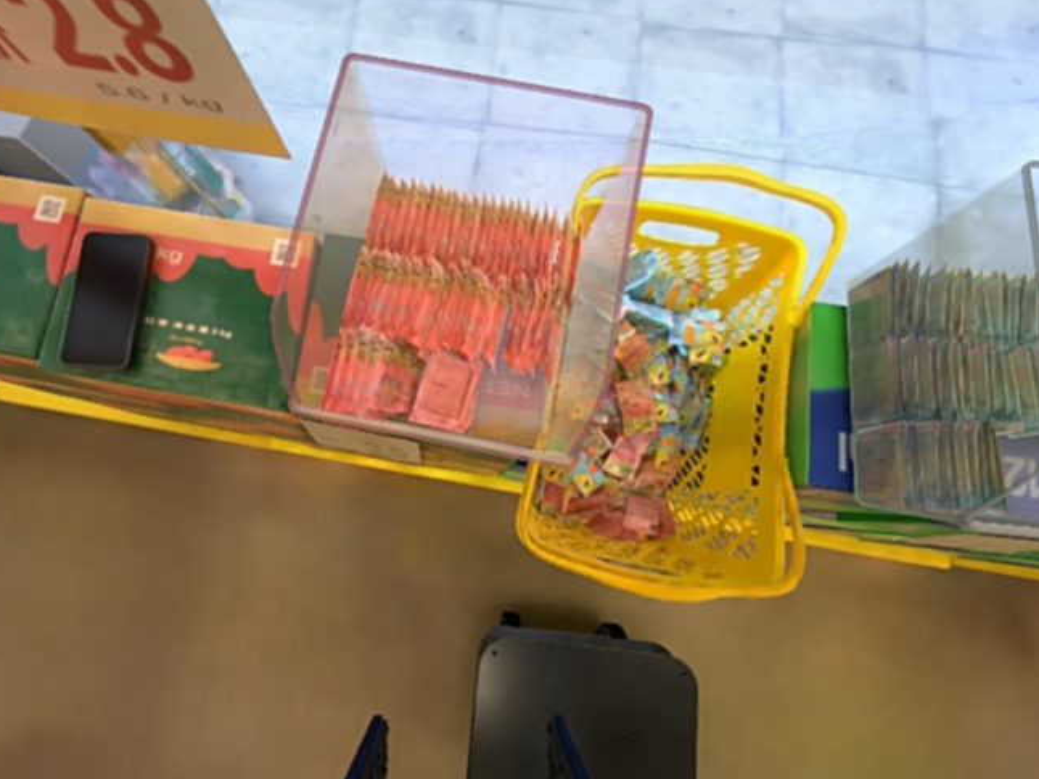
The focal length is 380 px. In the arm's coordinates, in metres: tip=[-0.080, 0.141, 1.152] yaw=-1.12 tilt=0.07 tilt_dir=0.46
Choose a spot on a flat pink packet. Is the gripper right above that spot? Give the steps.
Flat pink packet: at (439, 379)
Spot straight below the gripper: (468, 526)
Gap right in the image ≈ -0.029 m
Gap up in the image ≈ 0.220 m
Image right, in the arm's axes = (cos(yaw), sin(yaw)) = (cos(-1.12), sin(-1.12)) = (0.436, -0.900)
Image up, in the arm's axes = (-sin(yaw), cos(yaw)) = (0.900, 0.436)
Move = gap right × image right + gap up × image up = -0.029 × (0.436, -0.900) + 0.220 × (0.900, 0.436) = (0.185, 0.122) m
Target = tip + move = (-0.080, 0.141) + (0.185, 0.122) = (0.105, 0.263) m
Length of the move = √(0.185² + 0.122²) = 0.222 m
Lined up (within 0.02 m)? 0.222 ≥ 0.02, so no
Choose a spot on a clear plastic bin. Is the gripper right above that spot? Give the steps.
Clear plastic bin: at (488, 137)
Spot straight below the gripper: (468, 526)
Gap right in the image ≈ 0.018 m
Gap up in the image ≈ 0.421 m
Image right, in the arm's axes = (cos(yaw), sin(yaw)) = (cos(-1.12), sin(-1.12)) = (0.436, -0.900)
Image up, in the arm's axes = (-sin(yaw), cos(yaw)) = (0.900, 0.436)
Move = gap right × image right + gap up × image up = 0.018 × (0.436, -0.900) + 0.421 × (0.900, 0.436) = (0.387, 0.167) m
Target = tip + move = (-0.080, 0.141) + (0.387, 0.167) = (0.307, 0.308) m
Length of the move = √(0.387² + 0.167²) = 0.421 m
Lined up (within 0.02 m)? 0.421 ≥ 0.02, so no
